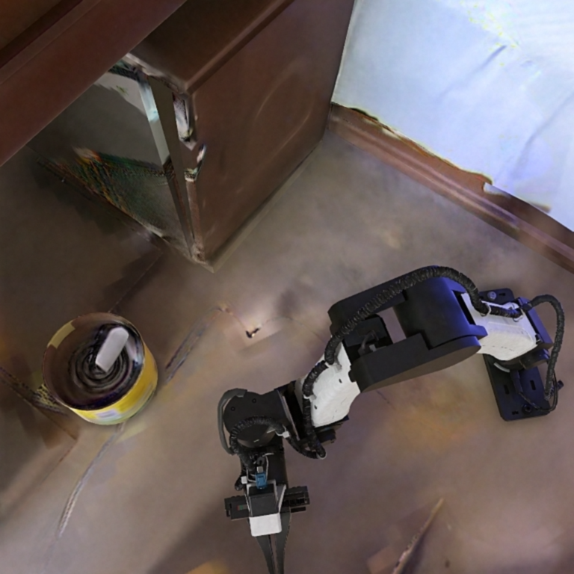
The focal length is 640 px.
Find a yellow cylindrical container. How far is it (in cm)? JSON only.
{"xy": [103, 350], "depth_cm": 87.3}
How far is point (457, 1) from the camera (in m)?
0.739
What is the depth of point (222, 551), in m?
0.856
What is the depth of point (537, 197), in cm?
89.7
